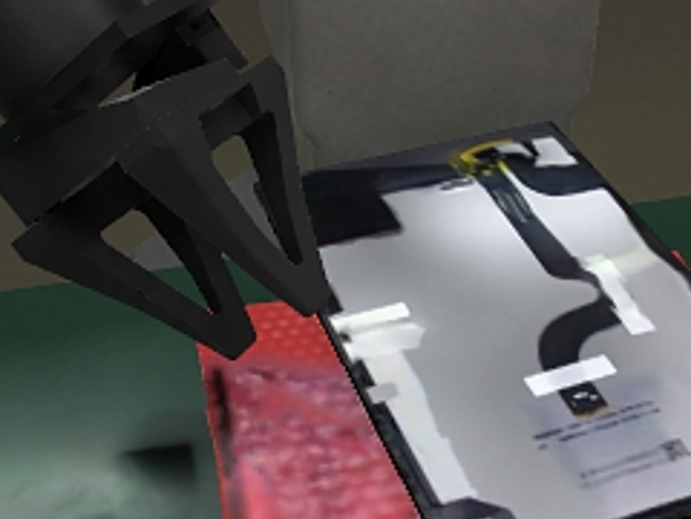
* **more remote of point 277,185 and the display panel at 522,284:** the display panel at 522,284
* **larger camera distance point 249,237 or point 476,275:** point 476,275
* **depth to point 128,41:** 13.3 inches
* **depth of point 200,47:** 15.0 inches
